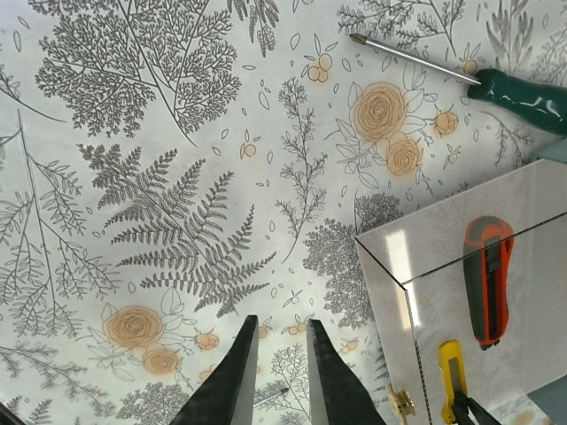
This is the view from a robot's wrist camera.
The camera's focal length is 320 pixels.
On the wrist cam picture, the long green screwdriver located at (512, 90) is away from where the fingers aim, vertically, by 12.6cm up.
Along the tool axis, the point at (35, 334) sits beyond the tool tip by 5.7cm.
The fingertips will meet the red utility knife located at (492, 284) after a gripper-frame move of 18.9cm right, 3.6cm down and 12.5cm forward.
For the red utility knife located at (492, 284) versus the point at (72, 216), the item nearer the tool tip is the point at (72, 216).
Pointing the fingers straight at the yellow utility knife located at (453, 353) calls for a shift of 16.8cm right and 11.6cm down.
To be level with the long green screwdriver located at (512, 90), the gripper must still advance 9.1cm.
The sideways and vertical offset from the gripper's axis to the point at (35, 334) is 17.5cm left and 3.9cm down.
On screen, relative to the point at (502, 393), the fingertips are higher.
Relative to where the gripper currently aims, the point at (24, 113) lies 14.1cm left and 11.0cm up.
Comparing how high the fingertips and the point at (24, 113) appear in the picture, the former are lower.
